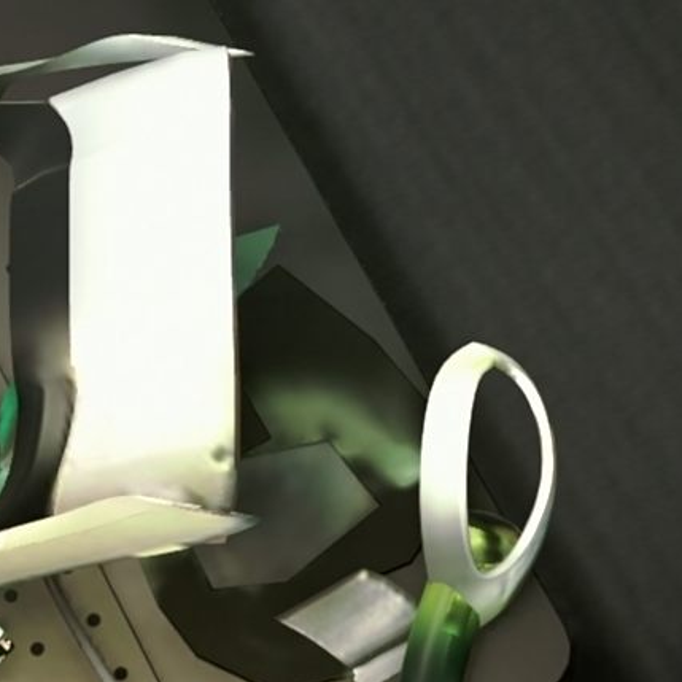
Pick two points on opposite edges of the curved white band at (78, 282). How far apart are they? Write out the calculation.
True size ≈ 19.9 cm
Opposite edges: (74, 570), (82, 46)
Apparent size = √((82 − 74)² + (570 − 46)²) = 524 px
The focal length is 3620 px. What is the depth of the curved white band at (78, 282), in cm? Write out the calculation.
Distance = focal length × true size / apparent size = 3620 × 19.9 / 524 = 137.5 cm
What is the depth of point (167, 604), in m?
1.45
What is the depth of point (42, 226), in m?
1.29
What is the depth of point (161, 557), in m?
1.46
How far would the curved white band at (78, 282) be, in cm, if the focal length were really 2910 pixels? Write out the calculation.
Distance = focal length × true size / apparent size = 2910 × 19.9 / 524 = 110.5 cm
